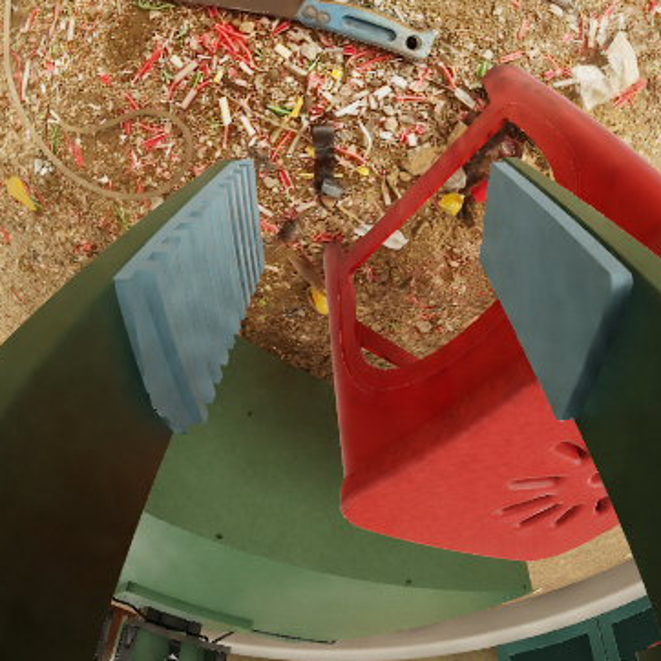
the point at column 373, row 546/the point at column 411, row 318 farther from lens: The point at column 411, row 318.
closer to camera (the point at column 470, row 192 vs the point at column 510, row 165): The point at column 510, row 165.
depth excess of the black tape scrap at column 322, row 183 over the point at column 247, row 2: 4 inches.
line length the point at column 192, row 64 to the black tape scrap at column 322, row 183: 6 inches.
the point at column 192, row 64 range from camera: 11 inches.
